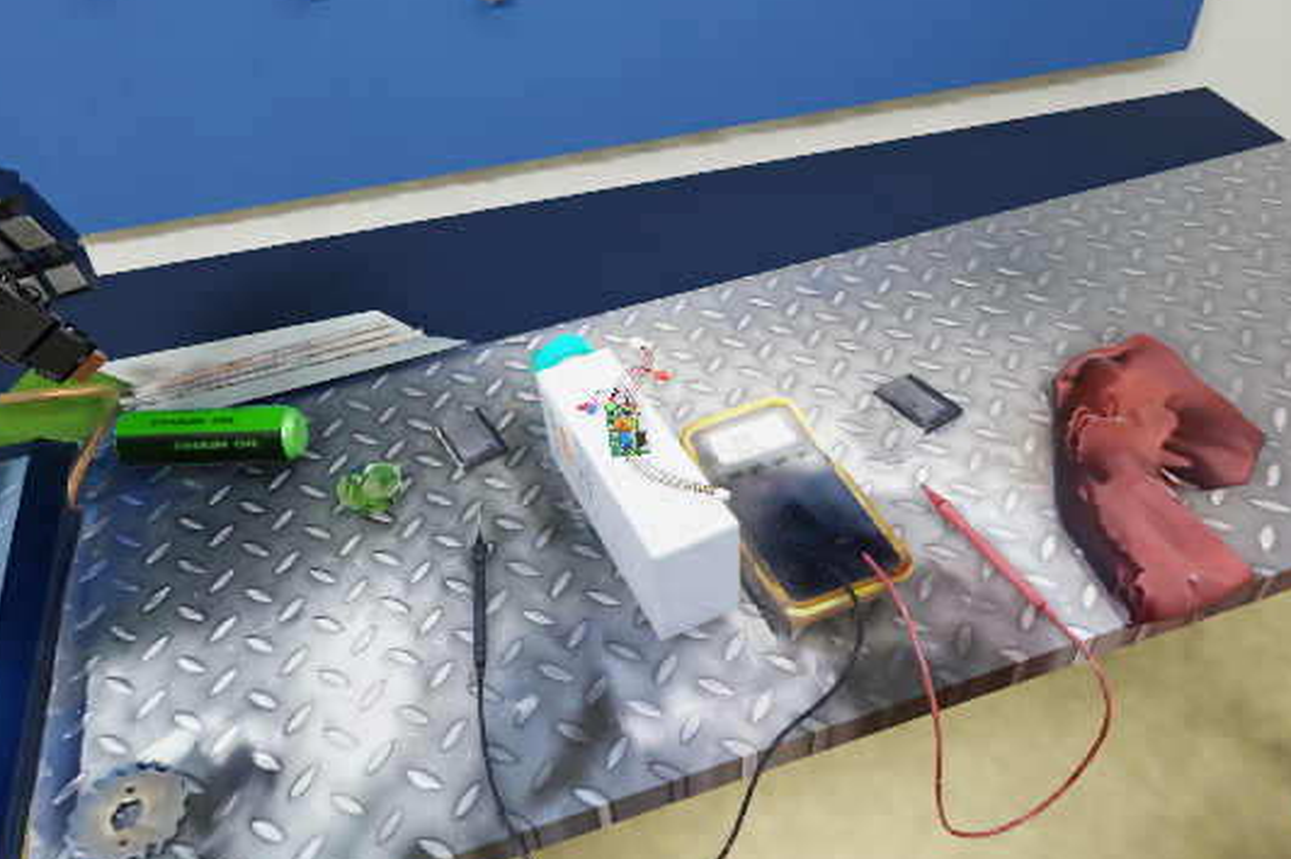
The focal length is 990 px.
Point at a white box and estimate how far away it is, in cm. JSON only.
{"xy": [678, 590], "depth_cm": 65.0}
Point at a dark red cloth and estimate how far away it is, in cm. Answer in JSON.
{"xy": [1146, 425], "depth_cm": 75.6}
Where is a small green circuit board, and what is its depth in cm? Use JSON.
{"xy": [629, 428], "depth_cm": 69.7}
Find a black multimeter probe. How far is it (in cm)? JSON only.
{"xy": [479, 583], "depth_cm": 72.2}
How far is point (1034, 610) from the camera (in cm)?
67.7
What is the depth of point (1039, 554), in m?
0.71
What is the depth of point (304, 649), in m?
0.71
